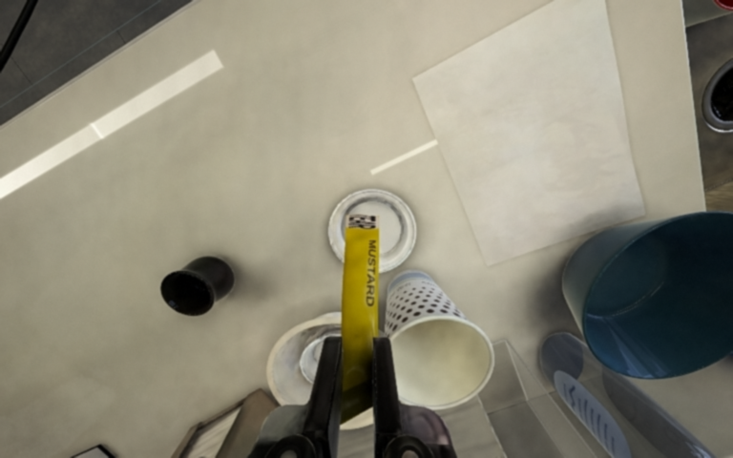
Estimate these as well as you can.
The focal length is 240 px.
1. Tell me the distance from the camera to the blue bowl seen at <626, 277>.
From the lens, the blue bowl seen at <626, 277> is about 0.287 metres away.
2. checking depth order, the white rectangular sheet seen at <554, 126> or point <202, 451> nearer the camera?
Measured from the camera, the closer of the white rectangular sheet seen at <554, 126> and point <202, 451> is the white rectangular sheet seen at <554, 126>.
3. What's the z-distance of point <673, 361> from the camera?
The camera depth at point <673, 361> is 0.253 metres.
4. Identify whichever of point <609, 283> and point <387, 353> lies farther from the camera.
Comparing how far point <609, 283> and point <387, 353> are from the camera, the farther is point <609, 283>.
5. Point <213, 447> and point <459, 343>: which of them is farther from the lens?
Of point <213, 447> and point <459, 343>, the one farther from the camera is point <213, 447>.
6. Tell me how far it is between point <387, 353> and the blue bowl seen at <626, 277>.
From point <387, 353> to the blue bowl seen at <626, 277> it is 0.363 metres.
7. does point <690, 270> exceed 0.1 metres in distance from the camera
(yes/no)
Yes
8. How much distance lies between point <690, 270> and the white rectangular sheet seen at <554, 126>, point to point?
Going straight from point <690, 270> to the white rectangular sheet seen at <554, 126> covers 0.224 metres.
